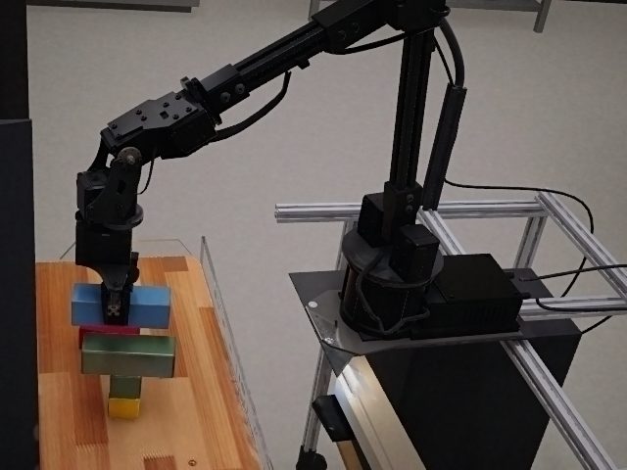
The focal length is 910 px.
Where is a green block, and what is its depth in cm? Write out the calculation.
Pixel: (151, 362)
Endpoints: (81, 352), (175, 357)
Size in the image = √((175 − 81)² + (357 − 352)²) = 94 px
Actual size ≈ 8.7 cm
Distance from the camera = focal length × actual size ÷ size in the image = 910 × 8.7 ÷ 94 = 84.2 cm
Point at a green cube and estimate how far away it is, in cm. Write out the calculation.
Pixel: (130, 385)
Endpoints: (109, 386), (140, 387)
Size in the image = √((140 − 109)² + (387 − 386)²) = 31 px
Actual size ≈ 2.9 cm
Distance from the camera = focal length × actual size ÷ size in the image = 910 × 2.9 ÷ 31 = 85.1 cm
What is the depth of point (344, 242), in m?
0.98
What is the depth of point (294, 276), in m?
1.07
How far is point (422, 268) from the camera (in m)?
0.93
